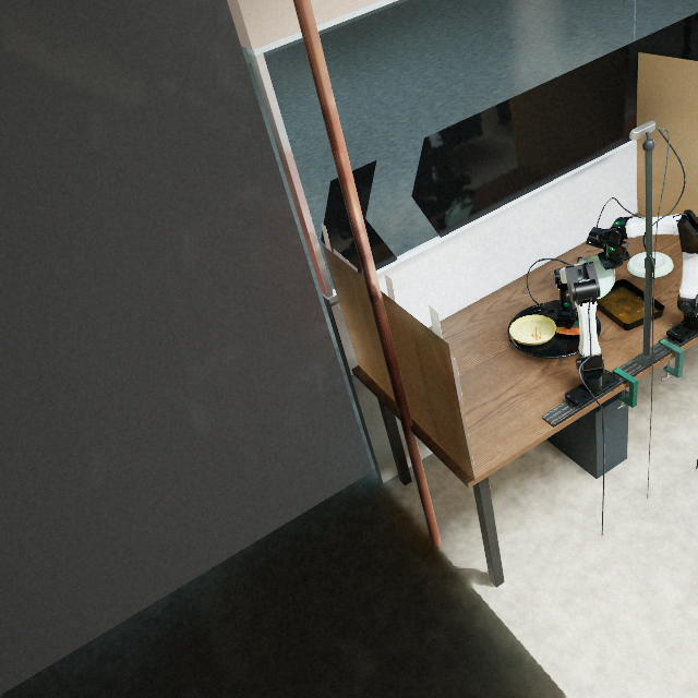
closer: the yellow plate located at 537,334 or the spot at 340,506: the yellow plate located at 537,334
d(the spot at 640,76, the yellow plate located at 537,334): 1.20 m
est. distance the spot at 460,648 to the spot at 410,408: 0.95 m
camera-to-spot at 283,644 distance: 2.80 m
